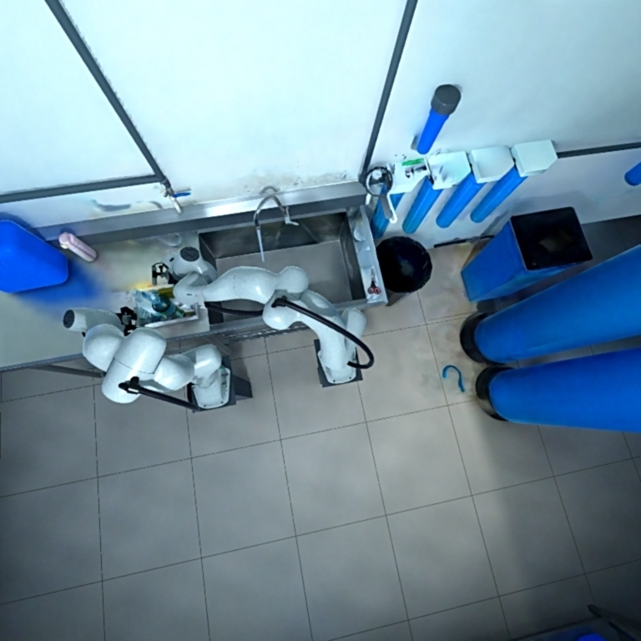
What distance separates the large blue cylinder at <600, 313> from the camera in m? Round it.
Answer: 1.5m
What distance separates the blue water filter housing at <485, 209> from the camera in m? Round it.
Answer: 2.1m
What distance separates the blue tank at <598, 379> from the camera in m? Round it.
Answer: 1.6m
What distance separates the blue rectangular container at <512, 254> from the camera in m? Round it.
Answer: 2.1m
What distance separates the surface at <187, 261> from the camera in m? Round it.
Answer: 1.3m
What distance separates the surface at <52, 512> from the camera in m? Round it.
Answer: 2.3m
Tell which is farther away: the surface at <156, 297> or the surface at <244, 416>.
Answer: the surface at <244, 416>
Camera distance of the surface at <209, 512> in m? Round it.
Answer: 2.3m
